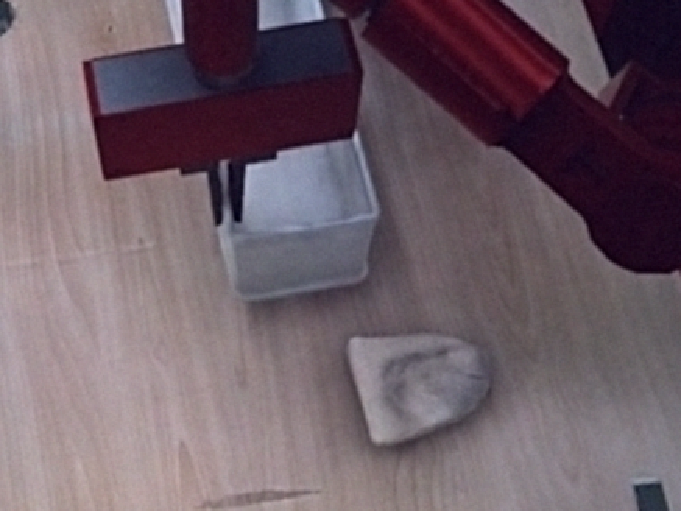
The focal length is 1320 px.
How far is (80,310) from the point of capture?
103.0 centimetres

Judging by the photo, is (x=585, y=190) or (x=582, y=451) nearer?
(x=585, y=190)

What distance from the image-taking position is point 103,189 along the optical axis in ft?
3.547

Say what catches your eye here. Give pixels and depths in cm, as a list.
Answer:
- beige folded cloth [401,407]: 98.1 cm

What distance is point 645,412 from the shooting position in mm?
1022

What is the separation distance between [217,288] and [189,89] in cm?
29.9

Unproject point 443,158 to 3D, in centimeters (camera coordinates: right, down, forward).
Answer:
(8.4, -8.0, 111.3)

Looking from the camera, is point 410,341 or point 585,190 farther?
point 410,341

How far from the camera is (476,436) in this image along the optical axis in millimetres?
1004

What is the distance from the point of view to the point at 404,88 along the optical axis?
3.749 feet

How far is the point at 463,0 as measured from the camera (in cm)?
66.0

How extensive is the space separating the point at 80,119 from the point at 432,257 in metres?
0.319

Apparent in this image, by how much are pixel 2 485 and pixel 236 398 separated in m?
0.188

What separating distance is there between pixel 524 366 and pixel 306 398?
16.8 cm

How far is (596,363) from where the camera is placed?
3.404 ft

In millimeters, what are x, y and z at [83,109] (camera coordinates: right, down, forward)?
(-219, -125, 1115)

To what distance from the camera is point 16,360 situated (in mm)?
1008
